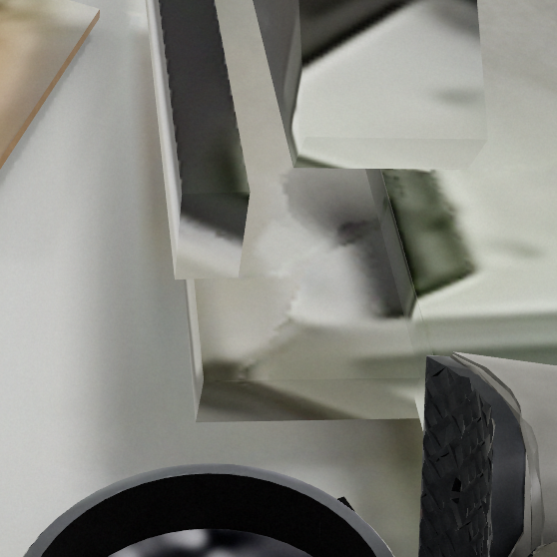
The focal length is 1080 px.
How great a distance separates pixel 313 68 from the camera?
0.20 metres

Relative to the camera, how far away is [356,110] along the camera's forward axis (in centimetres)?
19.8

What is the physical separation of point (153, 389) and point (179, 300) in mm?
25

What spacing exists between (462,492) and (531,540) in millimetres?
17

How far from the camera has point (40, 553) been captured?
129 millimetres

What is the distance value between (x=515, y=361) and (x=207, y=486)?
5.4cm

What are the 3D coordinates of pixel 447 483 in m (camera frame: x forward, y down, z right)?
(0.105, 0.019, 0.016)

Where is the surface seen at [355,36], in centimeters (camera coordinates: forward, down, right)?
(19.9, -4.5, 1.4)

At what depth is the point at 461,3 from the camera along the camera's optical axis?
8.06 inches

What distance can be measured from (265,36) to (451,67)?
1.80 inches

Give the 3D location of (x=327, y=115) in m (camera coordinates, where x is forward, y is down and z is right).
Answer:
(0.196, -0.030, 0.009)

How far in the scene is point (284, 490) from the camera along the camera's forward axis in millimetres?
141

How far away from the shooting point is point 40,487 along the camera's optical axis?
0.672 ft

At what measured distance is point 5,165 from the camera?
10.33 inches

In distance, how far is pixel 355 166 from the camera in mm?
207

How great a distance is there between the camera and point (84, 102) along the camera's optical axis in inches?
11.12

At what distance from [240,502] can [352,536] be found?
0.055 feet
